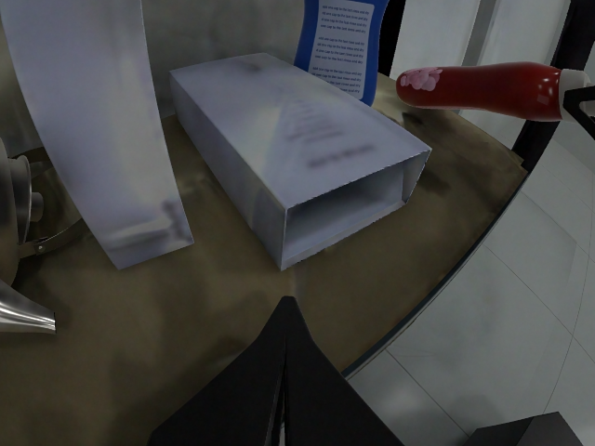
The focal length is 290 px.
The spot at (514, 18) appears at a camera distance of 70.4cm.
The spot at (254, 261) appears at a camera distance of 16.3cm.
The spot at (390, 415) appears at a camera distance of 55.4cm.
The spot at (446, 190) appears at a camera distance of 22.1cm.
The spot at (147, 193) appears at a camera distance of 12.6cm.
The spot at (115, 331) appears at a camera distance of 12.5cm.
